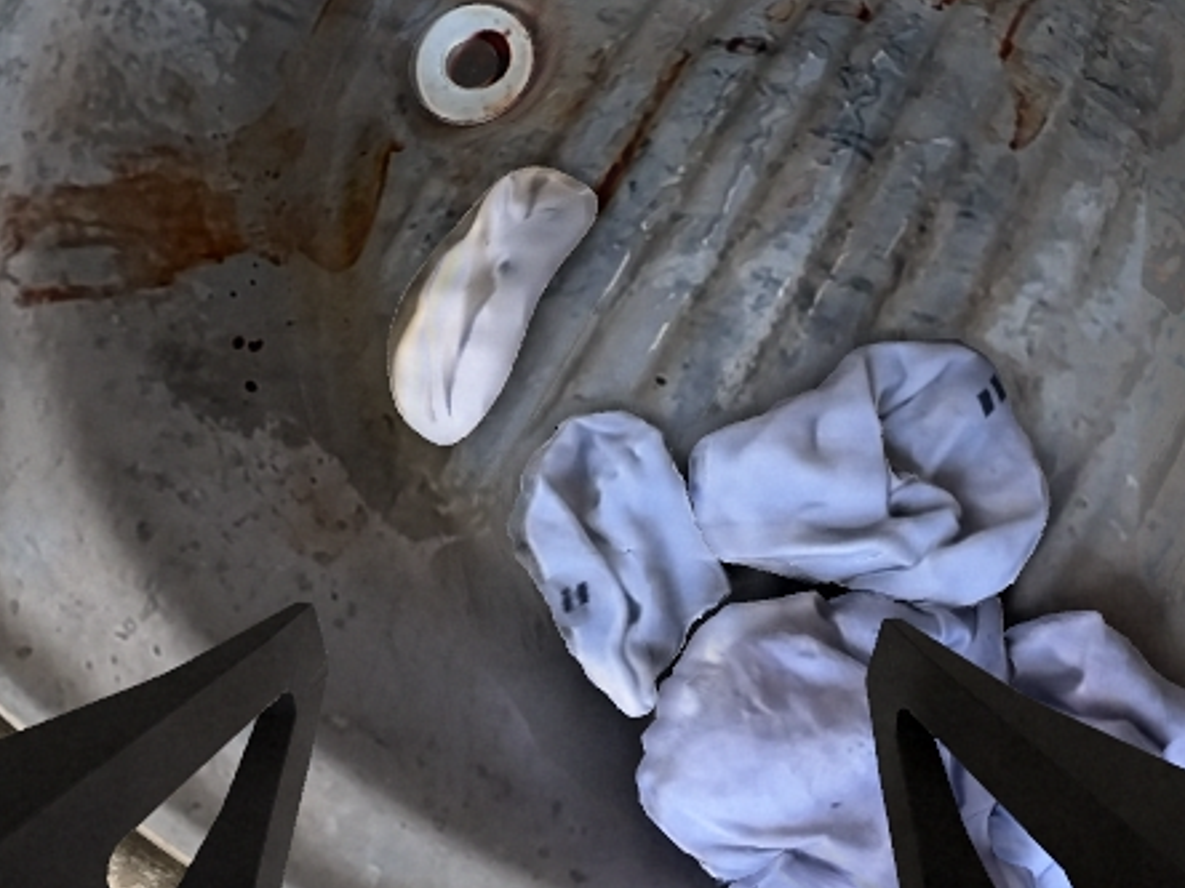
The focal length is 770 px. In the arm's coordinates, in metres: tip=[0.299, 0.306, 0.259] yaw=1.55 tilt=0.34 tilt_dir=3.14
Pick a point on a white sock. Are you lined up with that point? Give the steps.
White sock: at (449, 316)
Spot straight below the gripper: (607, 461)
Offset right in the image ≈ -0.063 m
Offset up in the image ≈ 0.053 m
Image right, in the arm's axes = (cos(yaw), sin(yaw)) = (cos(1.55), sin(1.55)) = (0.021, 1.000)
Image up, in the arm's axes = (-sin(yaw), cos(yaw)) = (-1.000, 0.021)
Move = offset right × image right + offset up × image up = -0.063 × (0.021, 1.000) + 0.053 × (-1.000, 0.021) = (-0.054, -0.062) m
Target = tip + move = (0.299, 0.306) + (-0.054, -0.062) = (0.245, 0.244) m
Distance to move = √((-0.054)² + (-0.062)²) = 0.082 m
Lined up (within 0.02 m)? 0.082 ≥ 0.02, so no
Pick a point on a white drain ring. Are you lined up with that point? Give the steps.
White drain ring: at (452, 25)
Spot straight below the gripper: (607, 461)
Offset right in the image ≈ -0.084 m
Offset up in the image ≈ 0.203 m
Image right, in the arm's axes = (cos(yaw), sin(yaw)) = (cos(1.55), sin(1.55)) = (0.021, 1.000)
Image up, in the arm's axes = (-sin(yaw), cos(yaw)) = (-1.000, 0.021)
Move = offset right × image right + offset up × image up = -0.084 × (0.021, 1.000) + 0.203 × (-1.000, 0.021) = (-0.205, -0.080) m
Target = tip + move = (0.299, 0.306) + (-0.205, -0.080) = (0.094, 0.226) m
Distance to move = √((-0.205)² + (-0.080)²) = 0.220 m
Lined up (within 0.02 m)? 0.220 ≥ 0.02, so no
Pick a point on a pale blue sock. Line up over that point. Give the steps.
Pale blue sock: at (903, 422)
Spot straight below the gripper: (607, 461)
Offset right in the image ≈ 0.109 m
Offset up in the image ≈ 0.019 m
Image right, in the arm's axes = (cos(yaw), sin(yaw)) = (cos(1.55), sin(1.55)) = (0.021, 1.000)
Image up, in the arm's axes = (-sin(yaw), cos(yaw)) = (-1.000, 0.021)
Move = offset right × image right + offset up × image up = 0.109 × (0.021, 1.000) + 0.019 × (-1.000, 0.021) = (-0.017, 0.109) m
Target = tip + move = (0.299, 0.306) + (-0.017, 0.109) = (0.282, 0.415) m
Distance to move = √((-0.017)² + 0.109²) = 0.110 m
Lined up already (within 0.02 m)? 0.110 ≥ 0.02, so no
